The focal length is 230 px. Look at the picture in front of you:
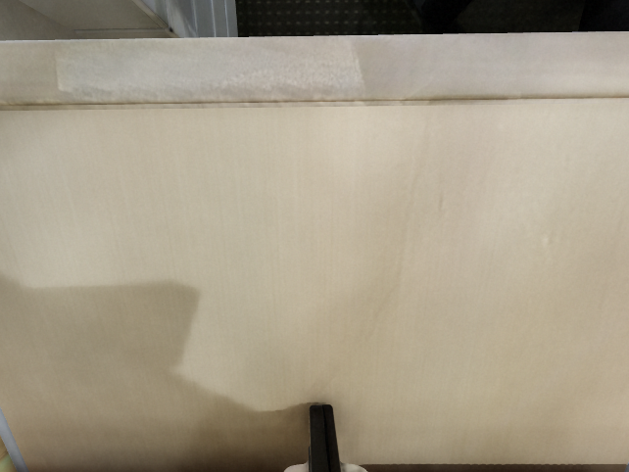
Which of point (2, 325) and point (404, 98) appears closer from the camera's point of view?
point (404, 98)

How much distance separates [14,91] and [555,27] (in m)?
1.126

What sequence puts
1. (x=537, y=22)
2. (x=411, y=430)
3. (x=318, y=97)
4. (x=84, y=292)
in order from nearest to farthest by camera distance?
(x=318, y=97), (x=84, y=292), (x=411, y=430), (x=537, y=22)

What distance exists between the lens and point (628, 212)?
0.094 metres

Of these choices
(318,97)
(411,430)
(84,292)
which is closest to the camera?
(318,97)

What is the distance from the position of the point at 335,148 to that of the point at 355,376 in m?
0.106

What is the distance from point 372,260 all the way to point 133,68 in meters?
0.112

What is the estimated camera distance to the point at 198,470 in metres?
0.133

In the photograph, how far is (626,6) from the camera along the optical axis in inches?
25.46

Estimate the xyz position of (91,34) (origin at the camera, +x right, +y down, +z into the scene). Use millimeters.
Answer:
(-274, -247, 265)

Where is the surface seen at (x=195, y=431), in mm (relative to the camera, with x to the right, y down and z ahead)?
(-64, 103, 124)

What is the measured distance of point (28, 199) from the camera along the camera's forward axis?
88 mm

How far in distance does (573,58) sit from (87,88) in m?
0.166

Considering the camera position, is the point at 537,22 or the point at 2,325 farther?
the point at 537,22

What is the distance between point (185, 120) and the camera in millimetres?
81

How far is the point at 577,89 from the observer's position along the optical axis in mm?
79

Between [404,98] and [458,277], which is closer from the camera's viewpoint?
[404,98]

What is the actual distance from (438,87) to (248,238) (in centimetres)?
8.9

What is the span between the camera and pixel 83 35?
266mm

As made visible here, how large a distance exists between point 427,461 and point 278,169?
17.3 cm

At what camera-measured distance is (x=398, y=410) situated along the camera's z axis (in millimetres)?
122

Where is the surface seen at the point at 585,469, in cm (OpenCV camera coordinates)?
(14.9, 12.8, 13.6)

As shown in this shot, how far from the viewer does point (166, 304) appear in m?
0.103
